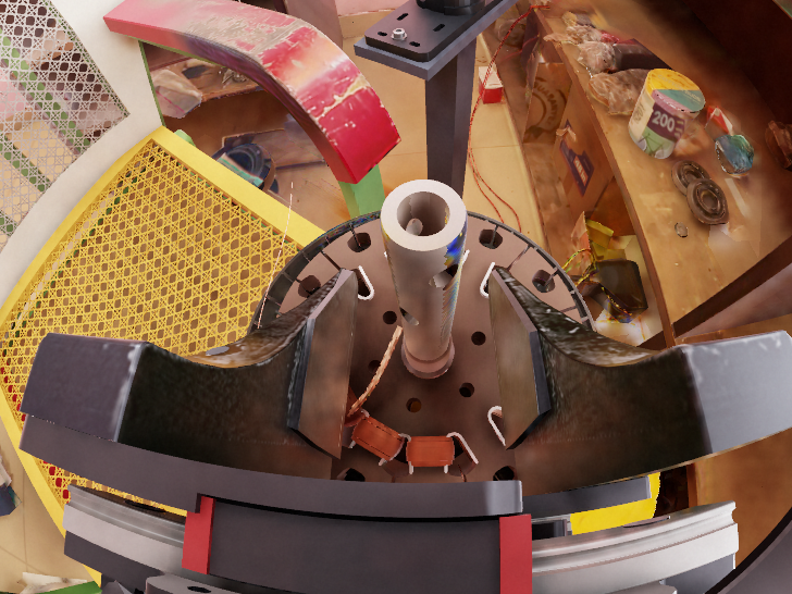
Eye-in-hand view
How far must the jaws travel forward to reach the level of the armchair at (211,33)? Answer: Approx. 18 centimetres.
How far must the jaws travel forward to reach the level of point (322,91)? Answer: Approx. 13 centimetres.
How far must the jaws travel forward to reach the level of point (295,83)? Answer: Approx. 13 centimetres.
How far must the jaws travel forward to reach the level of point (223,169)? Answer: Approx. 25 centimetres.
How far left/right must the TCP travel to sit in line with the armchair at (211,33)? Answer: Around 14 centimetres left.
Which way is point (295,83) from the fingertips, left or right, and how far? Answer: For point (295,83): 7 centimetres left.
